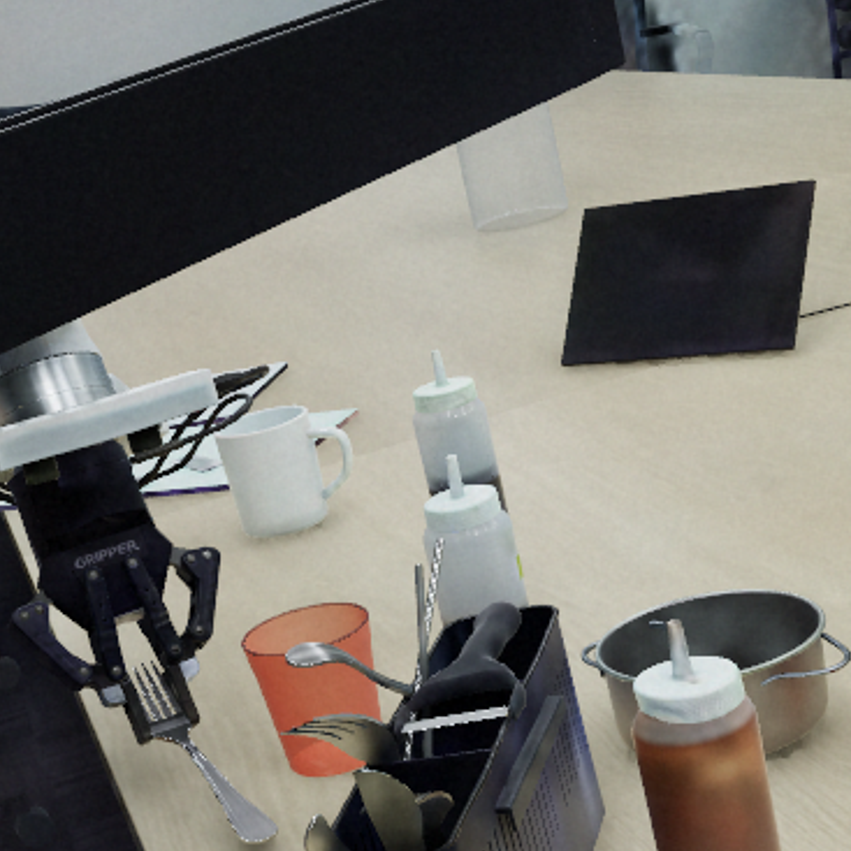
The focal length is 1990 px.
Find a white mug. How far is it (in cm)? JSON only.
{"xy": [249, 451], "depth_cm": 156.9}
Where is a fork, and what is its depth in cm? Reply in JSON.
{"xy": [246, 831], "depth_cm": 105.7}
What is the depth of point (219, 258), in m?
3.054
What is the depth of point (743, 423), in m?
1.586
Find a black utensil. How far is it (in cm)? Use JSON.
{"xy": [495, 675], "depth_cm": 88.4}
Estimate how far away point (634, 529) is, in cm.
140.7
